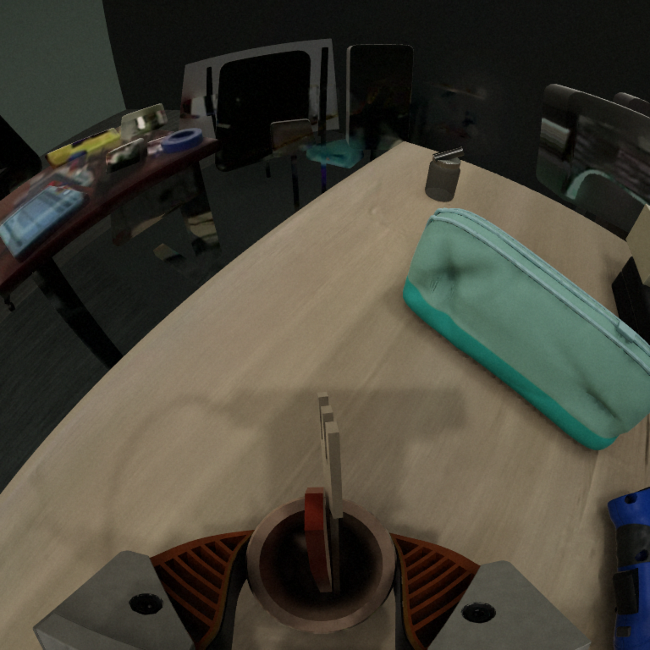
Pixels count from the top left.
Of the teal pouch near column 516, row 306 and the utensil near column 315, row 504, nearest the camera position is the utensil.
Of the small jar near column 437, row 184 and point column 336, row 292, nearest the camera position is point column 336, row 292.
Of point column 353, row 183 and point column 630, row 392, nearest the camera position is point column 630, row 392.
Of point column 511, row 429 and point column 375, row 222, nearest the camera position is point column 511, row 429.
